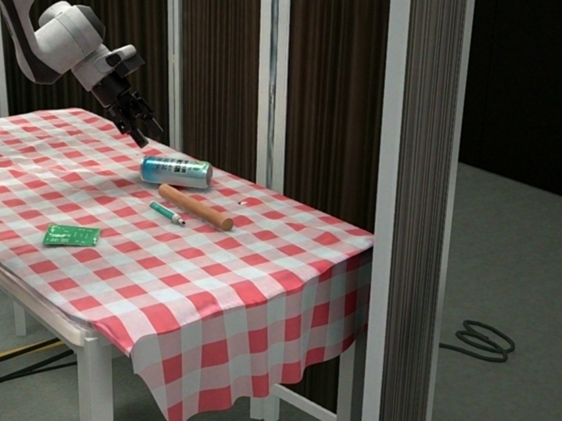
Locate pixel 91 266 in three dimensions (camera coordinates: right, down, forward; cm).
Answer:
(-32.5, 9.7, 169.8)

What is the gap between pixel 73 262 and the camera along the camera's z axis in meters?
1.709

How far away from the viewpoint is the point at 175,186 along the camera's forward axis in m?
2.112

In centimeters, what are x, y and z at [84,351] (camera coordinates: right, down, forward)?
(-30.3, 21.8, 152.2)

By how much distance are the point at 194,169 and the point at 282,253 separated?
378 mm

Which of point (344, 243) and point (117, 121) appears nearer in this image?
point (344, 243)

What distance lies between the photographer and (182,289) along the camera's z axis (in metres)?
1.626

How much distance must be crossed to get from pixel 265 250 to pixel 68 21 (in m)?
0.605

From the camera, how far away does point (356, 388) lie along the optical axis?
194.7 centimetres

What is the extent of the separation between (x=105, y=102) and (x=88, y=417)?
74.1 cm

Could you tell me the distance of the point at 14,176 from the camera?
2129 mm

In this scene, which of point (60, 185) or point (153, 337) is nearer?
point (153, 337)

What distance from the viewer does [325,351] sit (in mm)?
1778

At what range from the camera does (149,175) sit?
82.38 inches

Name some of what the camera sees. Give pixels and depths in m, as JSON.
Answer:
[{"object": "green flat packet", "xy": [68, 233], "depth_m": 1.806}, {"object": "brown wooden rod", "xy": [178, 197], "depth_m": 1.981}, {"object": "white marker", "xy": [176, 218], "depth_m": 1.895}]

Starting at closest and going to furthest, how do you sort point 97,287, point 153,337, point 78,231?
point 153,337
point 97,287
point 78,231

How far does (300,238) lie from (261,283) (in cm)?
21.2

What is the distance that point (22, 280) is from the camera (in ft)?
5.413
